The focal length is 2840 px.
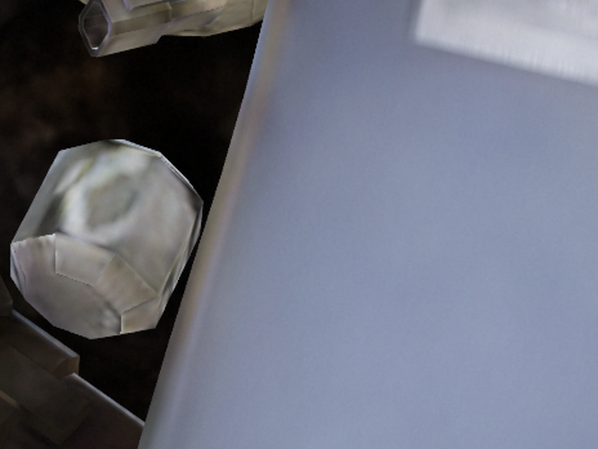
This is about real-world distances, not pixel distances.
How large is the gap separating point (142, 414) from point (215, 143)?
0.065 m

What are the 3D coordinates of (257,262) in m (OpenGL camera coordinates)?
(-0.005, -0.004, -0.315)

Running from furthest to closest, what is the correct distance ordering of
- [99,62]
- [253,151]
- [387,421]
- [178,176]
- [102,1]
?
[99,62] > [178,176] > [102,1] > [253,151] > [387,421]

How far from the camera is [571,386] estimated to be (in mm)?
311

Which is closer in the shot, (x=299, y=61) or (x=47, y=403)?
(x=299, y=61)

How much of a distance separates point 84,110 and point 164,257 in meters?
0.080

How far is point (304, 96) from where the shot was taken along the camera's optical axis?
332mm

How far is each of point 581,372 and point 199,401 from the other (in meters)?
0.043

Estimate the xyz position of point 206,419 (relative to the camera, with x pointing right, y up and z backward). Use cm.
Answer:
(-1.0, -2.1, -30.1)

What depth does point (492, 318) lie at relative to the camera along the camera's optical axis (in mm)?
316

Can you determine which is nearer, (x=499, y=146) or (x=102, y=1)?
(x=499, y=146)

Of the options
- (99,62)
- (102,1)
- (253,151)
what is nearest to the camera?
(253,151)

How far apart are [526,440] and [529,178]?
0.121 feet

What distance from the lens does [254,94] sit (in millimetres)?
330

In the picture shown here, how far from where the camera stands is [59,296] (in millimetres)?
514

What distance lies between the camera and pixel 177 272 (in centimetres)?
52.3

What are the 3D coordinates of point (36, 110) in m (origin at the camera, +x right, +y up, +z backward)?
(-0.054, 0.023, -0.584)

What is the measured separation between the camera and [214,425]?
301mm

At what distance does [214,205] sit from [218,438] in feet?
0.103

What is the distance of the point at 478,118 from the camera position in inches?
13.14

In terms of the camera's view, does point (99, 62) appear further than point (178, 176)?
Yes

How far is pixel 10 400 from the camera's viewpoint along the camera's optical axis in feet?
1.675
